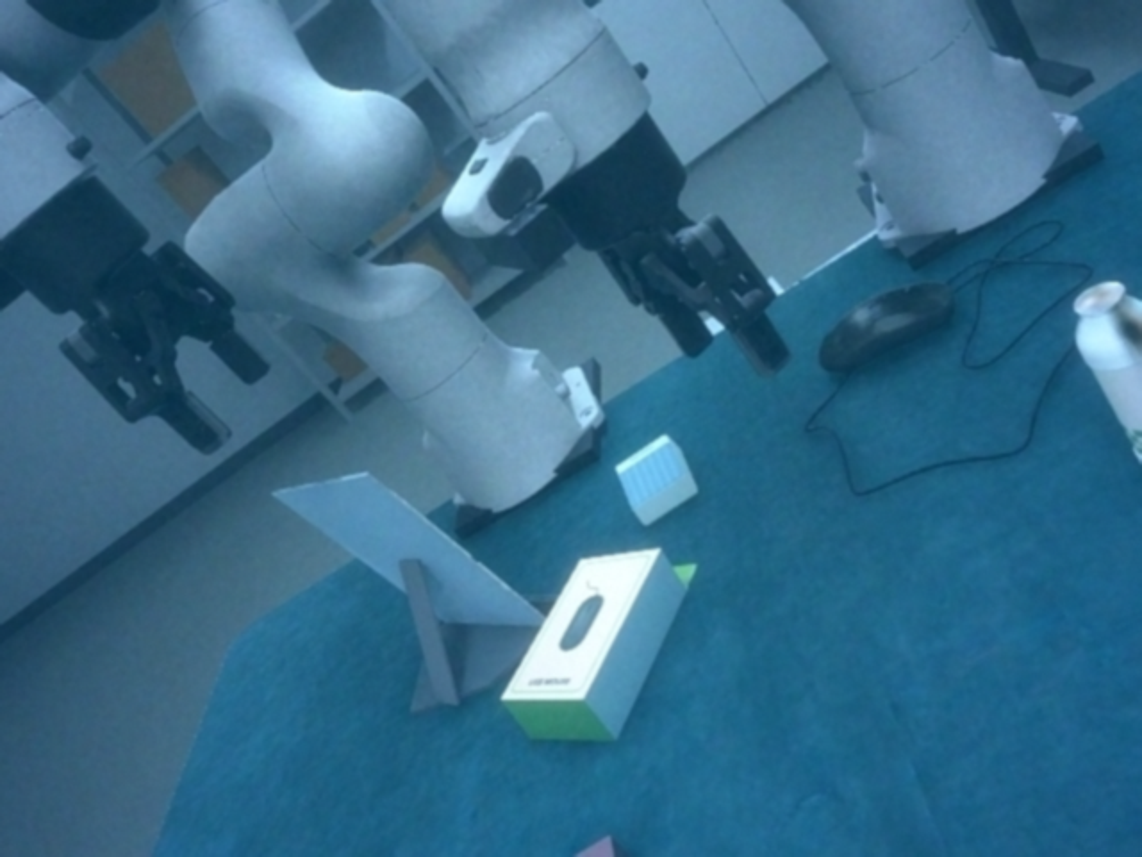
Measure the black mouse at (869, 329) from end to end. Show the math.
Real span ≈ 11.3 cm
Endpoints: (817, 354), (952, 291)
Span in the image = √((952 - 817)² + (354 - 291)²) = 149 px
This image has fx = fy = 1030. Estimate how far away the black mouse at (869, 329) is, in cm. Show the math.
Distance from the camera = focal length × real span / span in the image = 1030 × 11.3 / 149 = 78.1 cm
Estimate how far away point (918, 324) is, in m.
0.787
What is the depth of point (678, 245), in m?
0.549
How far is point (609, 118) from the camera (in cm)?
53.6
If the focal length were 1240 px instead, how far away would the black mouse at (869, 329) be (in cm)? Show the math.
Distance from the camera = focal length × real span / span in the image = 1240 × 11.3 / 149 = 94.0 cm
